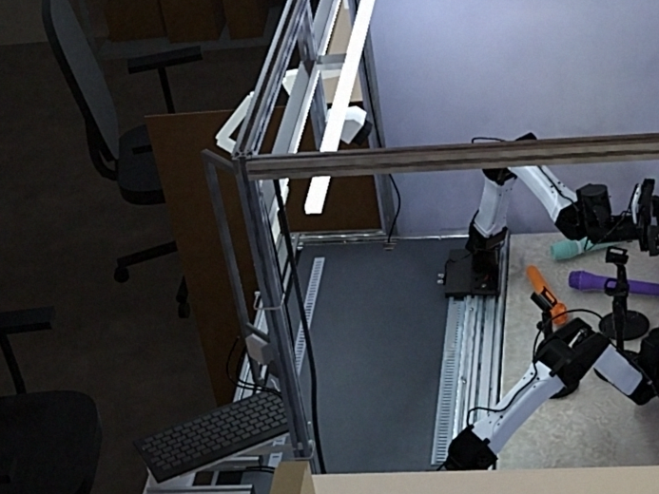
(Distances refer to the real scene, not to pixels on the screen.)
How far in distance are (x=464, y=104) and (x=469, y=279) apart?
1.413 feet

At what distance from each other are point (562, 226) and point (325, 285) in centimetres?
73.7

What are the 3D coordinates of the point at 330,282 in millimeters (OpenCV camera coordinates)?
(2, 90, 3588)

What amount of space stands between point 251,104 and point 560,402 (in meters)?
1.126

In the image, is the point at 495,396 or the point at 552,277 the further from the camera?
the point at 552,277

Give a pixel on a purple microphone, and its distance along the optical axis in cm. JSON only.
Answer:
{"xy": [575, 280], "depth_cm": 338.5}

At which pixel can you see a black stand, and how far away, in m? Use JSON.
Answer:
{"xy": [618, 323], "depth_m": 3.068}

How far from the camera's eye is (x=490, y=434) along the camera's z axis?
109.49 inches

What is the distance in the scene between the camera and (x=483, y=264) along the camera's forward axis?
346.8 cm

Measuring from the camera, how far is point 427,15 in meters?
3.383

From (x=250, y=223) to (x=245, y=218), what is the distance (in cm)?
1.3

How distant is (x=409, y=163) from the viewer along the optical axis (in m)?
2.162

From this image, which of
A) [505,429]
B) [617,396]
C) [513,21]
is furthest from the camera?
[513,21]

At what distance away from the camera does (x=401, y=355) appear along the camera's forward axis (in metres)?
3.302

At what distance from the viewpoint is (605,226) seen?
9.808ft

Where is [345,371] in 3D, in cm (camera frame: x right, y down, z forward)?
(3.7, 28.8, 328.1)

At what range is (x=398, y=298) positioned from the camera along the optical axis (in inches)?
137.41

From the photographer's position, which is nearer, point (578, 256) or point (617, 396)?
point (617, 396)

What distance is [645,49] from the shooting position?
3.358m
